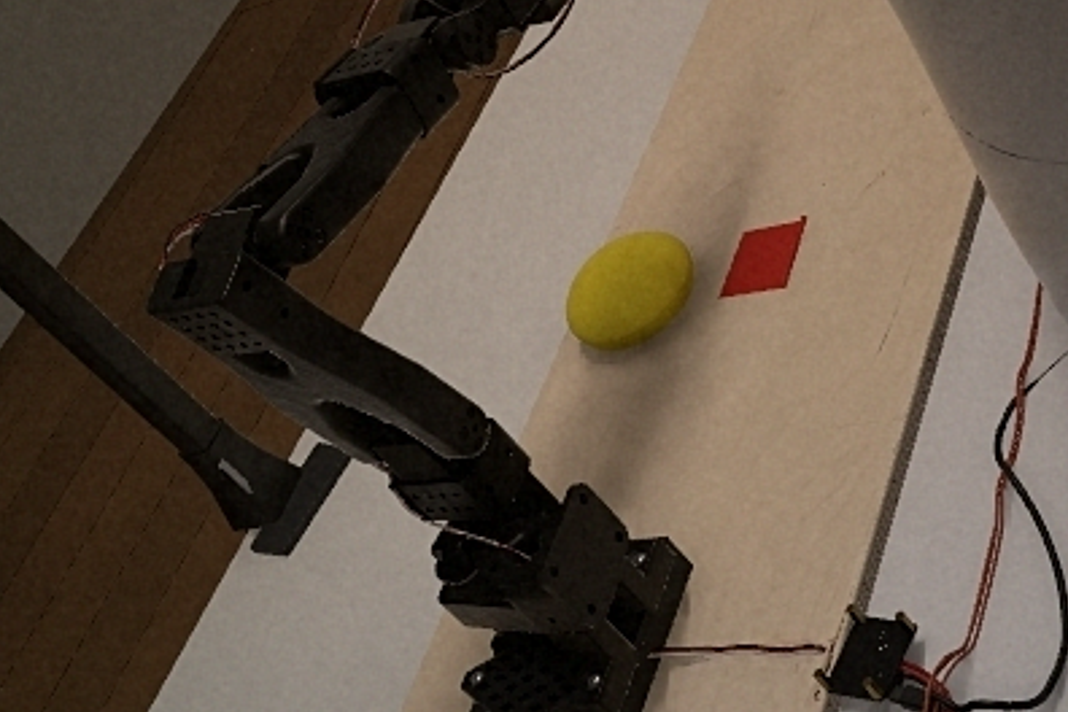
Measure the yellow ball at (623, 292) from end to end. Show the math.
Real span ≈ 7.6 cm
Endpoints: (566, 321), (691, 259)
Span in pixels = sqrt((691 - 566)^2 + (321 - 259)^2) = 140 px
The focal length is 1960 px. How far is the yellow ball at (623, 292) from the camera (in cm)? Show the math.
Depth = focal length * real span / span in pixels = 1960 * 7.6 / 140 = 106.4 cm
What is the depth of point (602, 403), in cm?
103.3
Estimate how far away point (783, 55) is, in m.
1.170
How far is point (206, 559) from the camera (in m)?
2.531
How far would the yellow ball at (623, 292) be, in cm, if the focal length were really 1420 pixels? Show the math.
Depth = focal length * real span / span in pixels = 1420 * 7.6 / 140 = 77.1 cm
